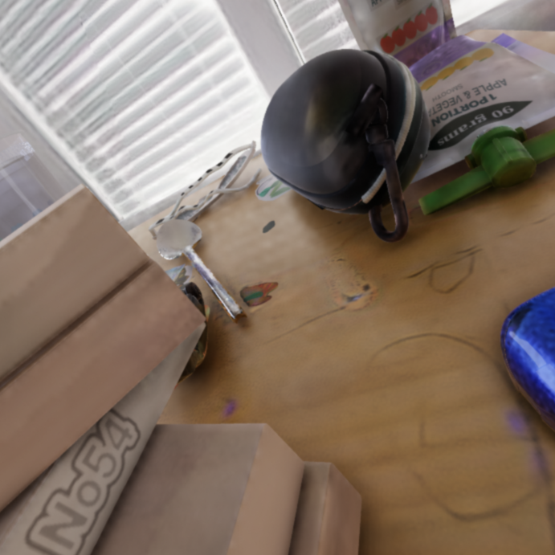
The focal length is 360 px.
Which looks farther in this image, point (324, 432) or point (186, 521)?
point (324, 432)

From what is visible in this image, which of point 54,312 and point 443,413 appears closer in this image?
point 54,312

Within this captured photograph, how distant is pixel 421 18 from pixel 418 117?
212 mm

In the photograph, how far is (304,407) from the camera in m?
0.114

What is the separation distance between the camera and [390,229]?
0.525 ft

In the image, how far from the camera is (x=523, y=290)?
0.106m

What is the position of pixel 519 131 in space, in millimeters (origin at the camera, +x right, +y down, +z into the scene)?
(92, -56, 140)

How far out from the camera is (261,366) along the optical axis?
5.42 inches

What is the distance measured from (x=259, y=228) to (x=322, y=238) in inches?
2.51

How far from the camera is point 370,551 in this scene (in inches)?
3.13

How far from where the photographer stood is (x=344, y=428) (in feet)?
0.336

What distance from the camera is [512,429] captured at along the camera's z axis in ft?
0.271

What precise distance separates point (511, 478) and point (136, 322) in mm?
79

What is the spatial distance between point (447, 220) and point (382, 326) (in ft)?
0.181

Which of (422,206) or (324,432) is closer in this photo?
(324,432)

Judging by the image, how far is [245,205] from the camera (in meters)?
0.286

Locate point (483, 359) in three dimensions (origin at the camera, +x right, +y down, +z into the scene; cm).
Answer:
(5.2, 2.1, 9.7)
